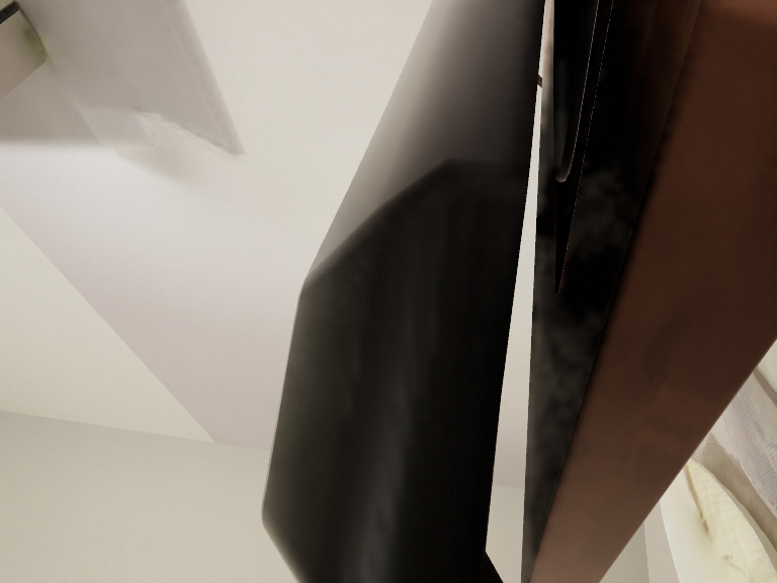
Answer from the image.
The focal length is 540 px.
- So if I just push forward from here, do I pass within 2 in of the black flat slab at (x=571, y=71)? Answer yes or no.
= No
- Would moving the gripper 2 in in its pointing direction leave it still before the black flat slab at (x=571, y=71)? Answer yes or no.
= No
